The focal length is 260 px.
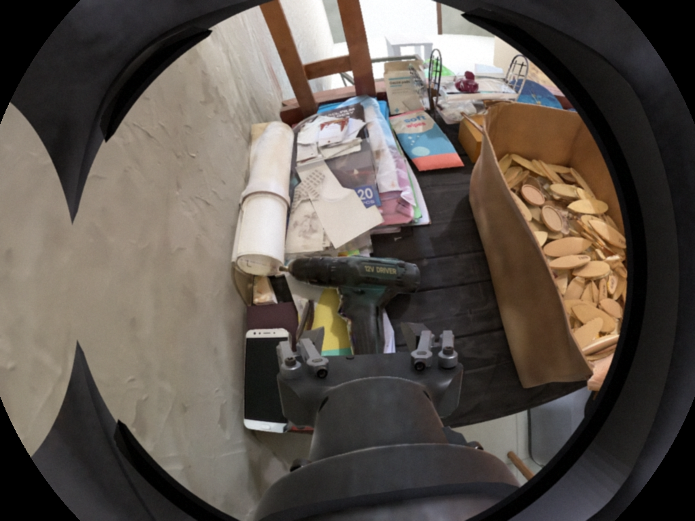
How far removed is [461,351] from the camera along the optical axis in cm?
32.8

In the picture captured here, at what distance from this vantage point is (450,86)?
0.493 meters

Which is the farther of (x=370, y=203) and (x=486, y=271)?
(x=370, y=203)

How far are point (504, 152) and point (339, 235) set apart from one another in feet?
1.070

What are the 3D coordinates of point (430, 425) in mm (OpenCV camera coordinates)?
(24, 48, 62)

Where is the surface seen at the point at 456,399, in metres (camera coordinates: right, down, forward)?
(0.055, 0.070, 0.108)

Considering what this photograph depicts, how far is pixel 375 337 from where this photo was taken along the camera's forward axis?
31.1 centimetres

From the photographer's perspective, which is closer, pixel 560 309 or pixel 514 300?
pixel 560 309

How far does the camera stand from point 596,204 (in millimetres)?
292

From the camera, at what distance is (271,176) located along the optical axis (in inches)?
16.83

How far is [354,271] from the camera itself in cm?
35.3

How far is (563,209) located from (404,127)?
0.386 metres

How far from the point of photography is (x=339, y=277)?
1.173 ft

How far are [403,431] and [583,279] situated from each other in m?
0.382

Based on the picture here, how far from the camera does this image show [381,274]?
1.138ft

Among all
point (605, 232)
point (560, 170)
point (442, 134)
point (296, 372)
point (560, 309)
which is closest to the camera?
point (296, 372)

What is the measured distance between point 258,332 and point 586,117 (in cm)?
40.3

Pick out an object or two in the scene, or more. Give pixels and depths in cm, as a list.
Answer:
- gauze box (407,93): 54.0 cm
- cordless drill (373,283): 34.9 cm
